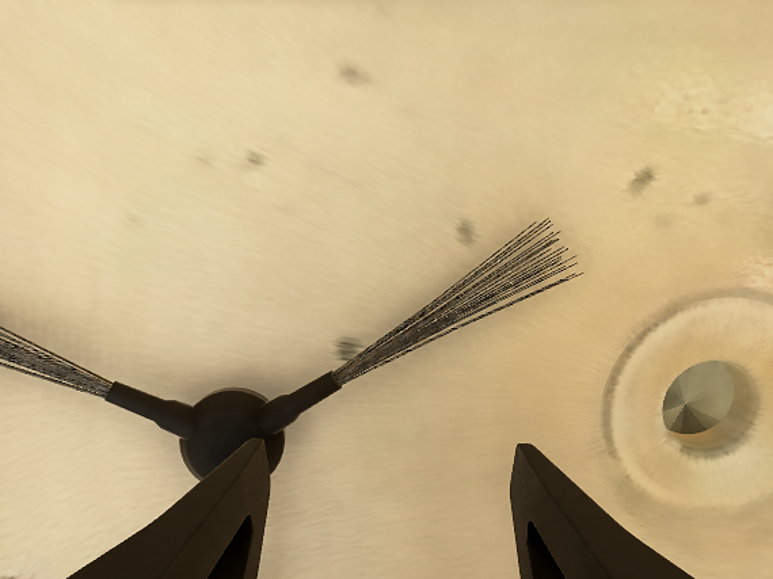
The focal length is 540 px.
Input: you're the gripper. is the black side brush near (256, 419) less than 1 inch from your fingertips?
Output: no
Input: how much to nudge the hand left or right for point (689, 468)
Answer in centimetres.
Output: 8.6 right
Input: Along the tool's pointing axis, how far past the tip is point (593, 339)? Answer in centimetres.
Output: 4.4
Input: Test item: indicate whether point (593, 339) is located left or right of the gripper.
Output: right
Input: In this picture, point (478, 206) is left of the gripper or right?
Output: right
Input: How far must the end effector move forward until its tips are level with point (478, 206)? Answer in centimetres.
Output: 5.0
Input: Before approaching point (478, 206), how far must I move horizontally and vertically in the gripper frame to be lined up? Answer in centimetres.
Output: 2.1 right, 3.9 up
